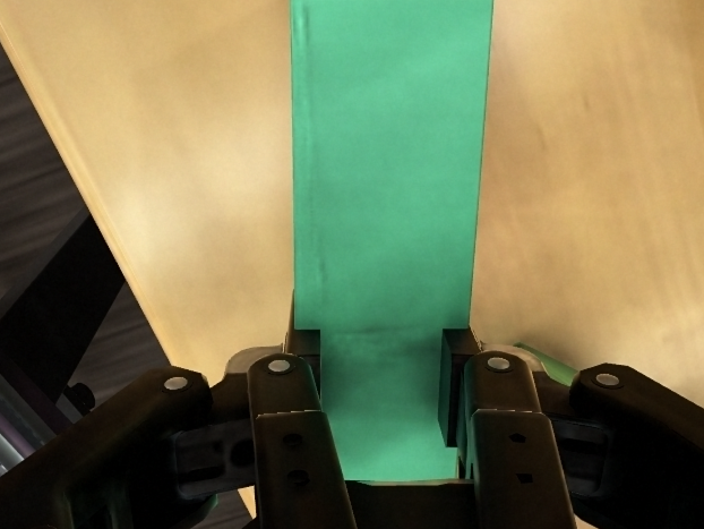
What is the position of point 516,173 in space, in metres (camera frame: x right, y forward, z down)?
(0.050, 0.236, -0.028)

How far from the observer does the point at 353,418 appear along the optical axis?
16.8 cm

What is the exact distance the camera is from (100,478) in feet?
0.37

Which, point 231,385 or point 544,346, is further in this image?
point 544,346

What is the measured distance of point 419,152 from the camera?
0.15 meters

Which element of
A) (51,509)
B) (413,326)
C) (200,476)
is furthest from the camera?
(413,326)

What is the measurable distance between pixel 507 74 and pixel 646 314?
0.09 metres

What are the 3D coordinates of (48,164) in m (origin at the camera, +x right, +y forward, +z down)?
(-0.515, 1.278, -0.169)

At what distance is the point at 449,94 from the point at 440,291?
4.0cm

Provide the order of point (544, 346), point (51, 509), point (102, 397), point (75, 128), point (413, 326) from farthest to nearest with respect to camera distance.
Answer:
point (102, 397)
point (544, 346)
point (75, 128)
point (413, 326)
point (51, 509)

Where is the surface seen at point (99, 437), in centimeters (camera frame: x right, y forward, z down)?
(-4.0, 11.8, 2.7)

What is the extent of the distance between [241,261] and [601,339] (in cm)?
12.2

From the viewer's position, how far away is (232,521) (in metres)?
1.60

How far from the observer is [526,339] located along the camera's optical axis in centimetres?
25.8

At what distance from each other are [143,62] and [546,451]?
0.16 metres

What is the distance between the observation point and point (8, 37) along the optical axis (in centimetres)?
21.4

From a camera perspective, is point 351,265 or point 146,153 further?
point 146,153

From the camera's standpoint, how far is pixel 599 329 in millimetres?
257

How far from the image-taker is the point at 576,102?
0.23 meters

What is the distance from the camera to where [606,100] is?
0.23 metres

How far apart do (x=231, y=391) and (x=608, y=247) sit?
0.15 meters

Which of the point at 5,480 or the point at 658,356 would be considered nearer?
the point at 5,480
